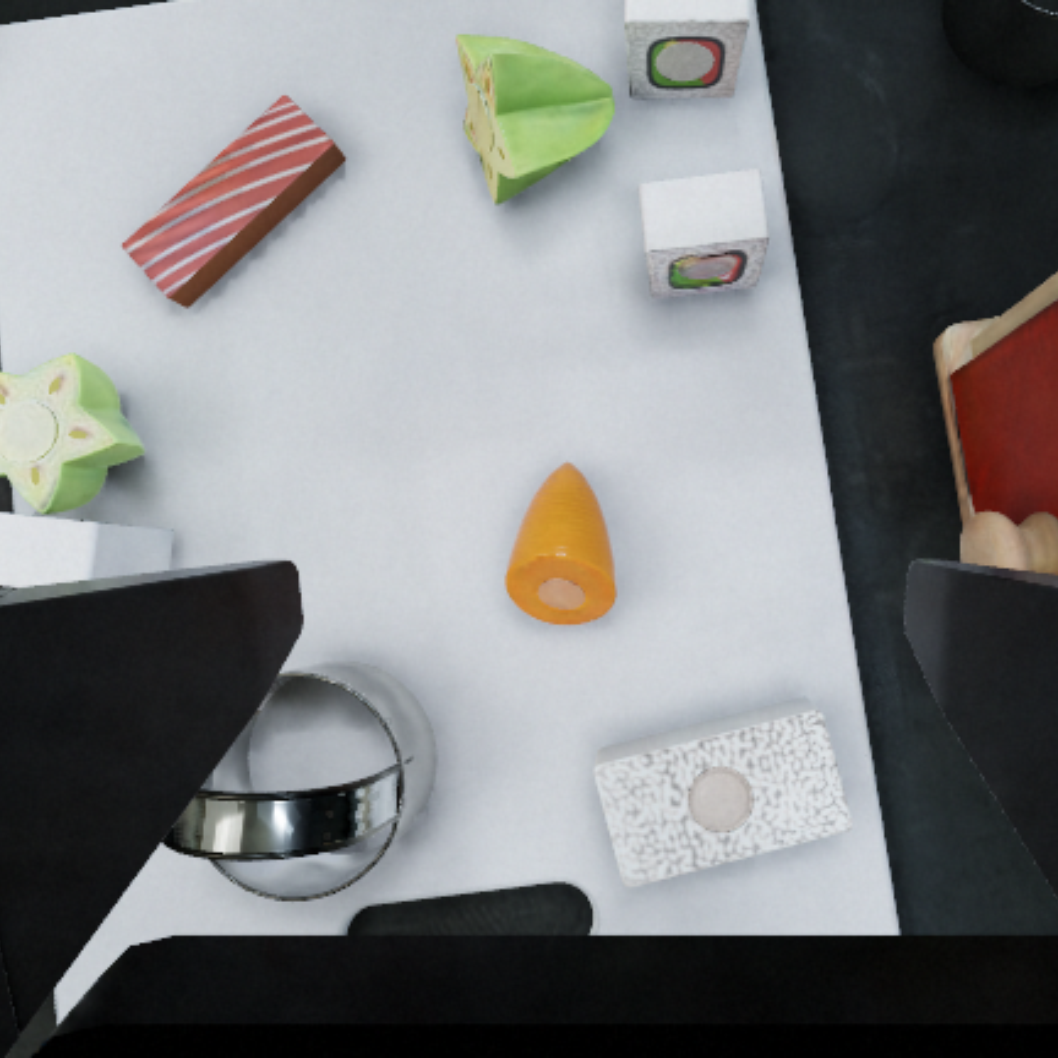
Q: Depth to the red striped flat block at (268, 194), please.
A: That's 9.9 inches.
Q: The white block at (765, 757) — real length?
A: Maybe 2.8 inches.
